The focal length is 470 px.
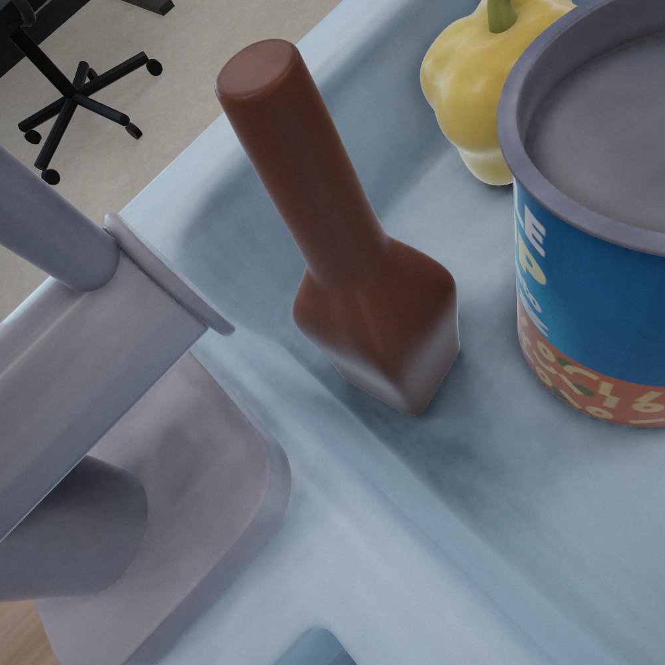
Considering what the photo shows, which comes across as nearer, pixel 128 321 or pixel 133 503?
pixel 128 321

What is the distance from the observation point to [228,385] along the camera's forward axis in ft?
0.357

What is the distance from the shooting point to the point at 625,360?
0.096 m

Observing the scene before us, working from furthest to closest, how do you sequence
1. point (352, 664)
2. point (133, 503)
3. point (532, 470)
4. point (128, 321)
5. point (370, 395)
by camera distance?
1. point (370, 395)
2. point (532, 470)
3. point (352, 664)
4. point (133, 503)
5. point (128, 321)

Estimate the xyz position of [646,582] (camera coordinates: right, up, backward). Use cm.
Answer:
(7.5, -5.9, -11.3)

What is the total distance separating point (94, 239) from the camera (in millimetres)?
58

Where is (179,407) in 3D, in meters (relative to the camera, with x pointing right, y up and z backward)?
(-0.032, -0.016, -0.100)

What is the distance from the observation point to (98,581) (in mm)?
83

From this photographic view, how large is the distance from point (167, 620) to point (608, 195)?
4.16 inches

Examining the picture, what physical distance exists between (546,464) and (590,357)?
0.042 meters

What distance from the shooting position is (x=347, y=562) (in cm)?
8.5

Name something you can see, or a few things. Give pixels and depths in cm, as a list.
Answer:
- brown sauce bottle (271, 98): 6.8 cm
- toy faucet knob (40, 225): 5.1 cm

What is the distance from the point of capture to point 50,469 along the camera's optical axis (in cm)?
6.3

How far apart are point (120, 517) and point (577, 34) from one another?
12.3 centimetres

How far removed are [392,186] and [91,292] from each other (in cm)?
15.1

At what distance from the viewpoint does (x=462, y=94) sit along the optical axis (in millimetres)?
133

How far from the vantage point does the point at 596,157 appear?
3.39 inches

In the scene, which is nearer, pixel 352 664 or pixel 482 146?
pixel 352 664
